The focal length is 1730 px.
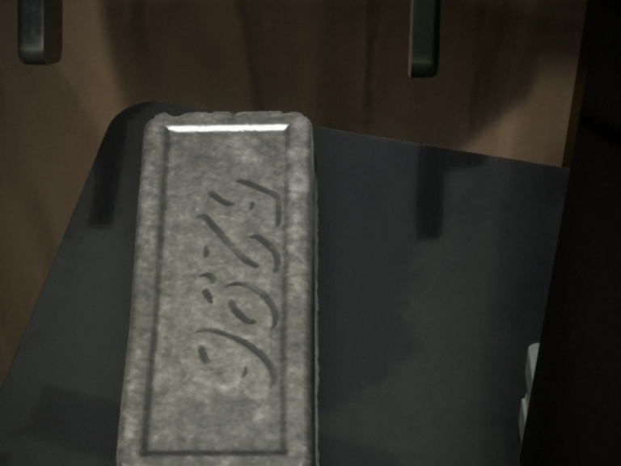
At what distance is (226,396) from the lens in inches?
18.03

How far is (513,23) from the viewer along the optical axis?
1002 mm

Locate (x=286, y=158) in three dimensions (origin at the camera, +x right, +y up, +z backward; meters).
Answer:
(-0.007, 0.022, -0.508)

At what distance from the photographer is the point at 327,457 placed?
0.477m

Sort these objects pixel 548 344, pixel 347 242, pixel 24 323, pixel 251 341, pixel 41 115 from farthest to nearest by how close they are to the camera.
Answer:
pixel 24 323 > pixel 41 115 > pixel 347 242 > pixel 251 341 > pixel 548 344

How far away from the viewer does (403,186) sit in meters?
0.535

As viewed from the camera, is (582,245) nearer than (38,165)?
Yes

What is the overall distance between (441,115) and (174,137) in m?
0.583

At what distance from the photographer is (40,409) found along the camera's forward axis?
489 millimetres

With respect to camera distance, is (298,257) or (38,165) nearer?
(298,257)

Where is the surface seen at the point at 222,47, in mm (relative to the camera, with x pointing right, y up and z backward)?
(-55, 117, -1091)

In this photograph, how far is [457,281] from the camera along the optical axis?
51.3 cm

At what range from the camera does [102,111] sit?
1.178 meters

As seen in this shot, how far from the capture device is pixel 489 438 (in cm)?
48.0

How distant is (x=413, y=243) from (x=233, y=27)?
57.2 centimetres

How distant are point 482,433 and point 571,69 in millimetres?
568

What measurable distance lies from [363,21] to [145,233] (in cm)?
56.5

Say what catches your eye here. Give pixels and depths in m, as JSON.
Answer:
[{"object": "grey rectangular block", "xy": [190, 377], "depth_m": 0.462}]
